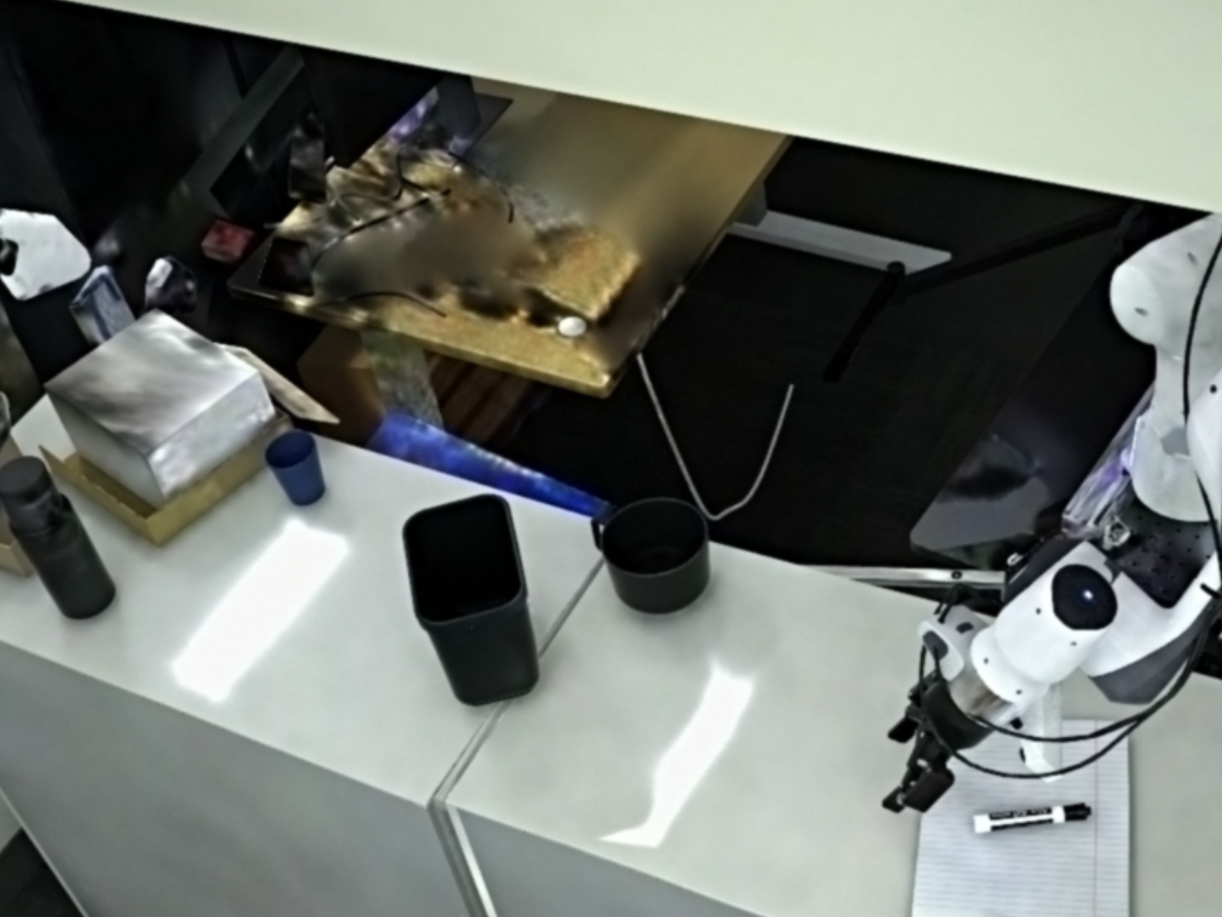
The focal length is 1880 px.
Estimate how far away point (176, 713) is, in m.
2.257
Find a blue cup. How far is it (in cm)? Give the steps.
Position in the image: (297, 477)
Edge pixels: (281, 435), (319, 499)
Apparent size = √((319 − 281)² + (499 − 435)²) = 74 px
Physical size ≈ 9.5 cm
Distance from the camera = focal length × physical size / apparent size = 1880 × 9.5 / 74 = 241.4 cm
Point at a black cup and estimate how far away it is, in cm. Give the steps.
Position in the image: (647, 580)
Edge pixels: (640, 501), (675, 612)
Apparent size = √((675 − 640)² + (612 − 501)²) = 116 px
Physical size ≈ 14.3 cm
Distance from the camera = focal length × physical size / apparent size = 1880 × 14.3 / 116 = 231.8 cm
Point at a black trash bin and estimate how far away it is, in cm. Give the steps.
Position in the image: (484, 562)
Edge pixels: (451, 501), (491, 702)
Apparent size = √((491 − 451)² + (702 − 501)²) = 205 px
Physical size ≈ 23.7 cm
Distance from the camera = focal length × physical size / apparent size = 1880 × 23.7 / 205 = 217.3 cm
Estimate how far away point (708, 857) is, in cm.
199.9
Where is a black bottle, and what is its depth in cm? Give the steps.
Position in the image: (84, 574)
Edge pixels: (7, 461), (98, 614)
Apparent size = √((98 − 7)² + (614 − 461)²) = 178 px
Physical size ≈ 22.9 cm
Distance from the camera = focal length × physical size / apparent size = 1880 × 22.9 / 178 = 241.9 cm
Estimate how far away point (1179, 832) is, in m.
1.938
